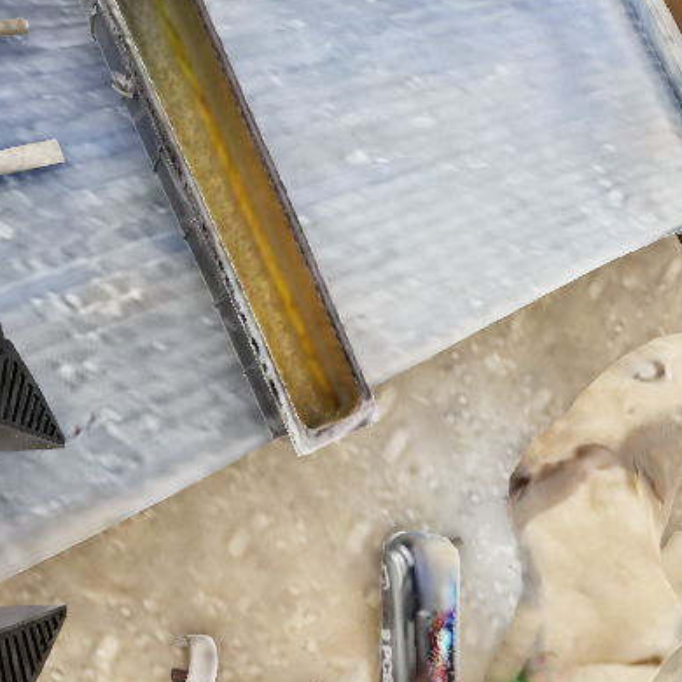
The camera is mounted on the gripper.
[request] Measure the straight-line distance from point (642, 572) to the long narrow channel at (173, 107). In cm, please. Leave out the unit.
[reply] 37.6
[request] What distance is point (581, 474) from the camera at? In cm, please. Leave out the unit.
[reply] 41.0
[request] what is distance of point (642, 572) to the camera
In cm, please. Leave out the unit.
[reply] 39.1
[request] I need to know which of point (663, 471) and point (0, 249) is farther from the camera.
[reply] point (663, 471)
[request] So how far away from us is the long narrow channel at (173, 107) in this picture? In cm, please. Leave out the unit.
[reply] 29.1
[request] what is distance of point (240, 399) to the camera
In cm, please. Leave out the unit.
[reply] 27.2
